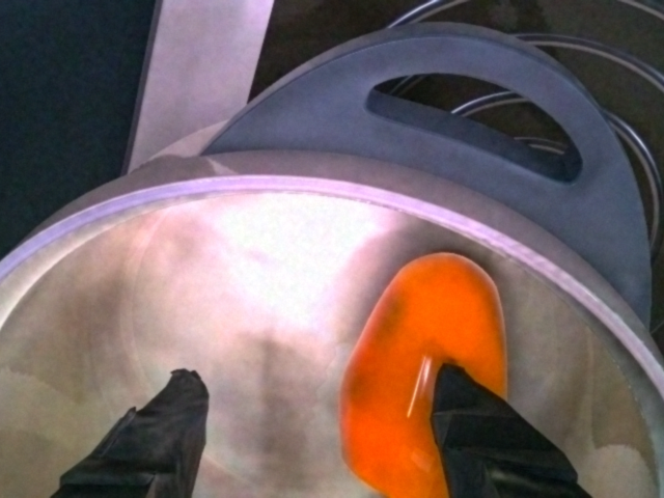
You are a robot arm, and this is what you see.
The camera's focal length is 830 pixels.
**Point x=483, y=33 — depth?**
98 mm.

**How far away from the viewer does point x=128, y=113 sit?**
192 mm.

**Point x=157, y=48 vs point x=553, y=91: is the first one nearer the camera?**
No.

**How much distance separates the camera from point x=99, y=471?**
111 mm.

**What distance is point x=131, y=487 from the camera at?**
109 mm.

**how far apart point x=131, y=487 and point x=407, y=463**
52 mm.

